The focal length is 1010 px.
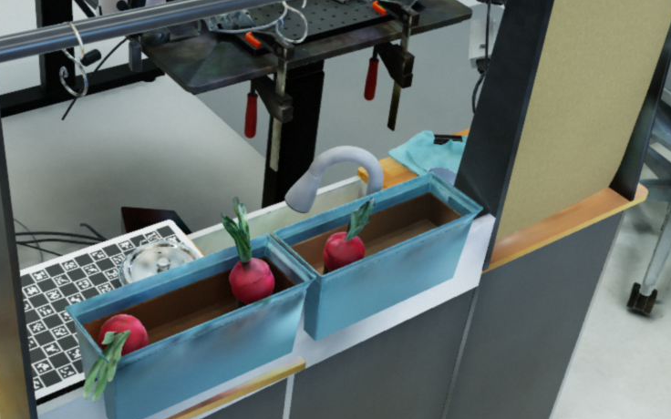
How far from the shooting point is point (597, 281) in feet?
5.70

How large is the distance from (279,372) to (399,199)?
0.27 metres

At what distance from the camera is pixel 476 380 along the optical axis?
1651mm

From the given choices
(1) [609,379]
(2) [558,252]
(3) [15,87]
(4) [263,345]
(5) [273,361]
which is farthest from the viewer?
(3) [15,87]

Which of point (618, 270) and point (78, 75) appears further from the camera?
point (78, 75)

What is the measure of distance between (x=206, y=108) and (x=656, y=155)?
3.956 feet

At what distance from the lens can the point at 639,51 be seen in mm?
1456

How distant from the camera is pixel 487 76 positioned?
1322 millimetres

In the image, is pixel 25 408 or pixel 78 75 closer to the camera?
pixel 25 408

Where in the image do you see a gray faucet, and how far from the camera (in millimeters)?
(302, 189), 1291 millimeters

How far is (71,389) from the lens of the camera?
45.18 inches

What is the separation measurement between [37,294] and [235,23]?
0.60 meters

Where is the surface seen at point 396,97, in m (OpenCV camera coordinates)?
(0.108, -0.201, 1.793)

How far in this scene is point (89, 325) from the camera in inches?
42.33

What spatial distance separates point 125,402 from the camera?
105.9 centimetres

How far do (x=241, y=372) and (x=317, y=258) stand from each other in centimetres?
18.0

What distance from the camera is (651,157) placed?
2.59 metres

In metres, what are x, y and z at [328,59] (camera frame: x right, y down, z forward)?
(-0.021, -0.460, 3.082)

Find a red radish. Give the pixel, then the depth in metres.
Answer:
[255,288], 1.135 metres
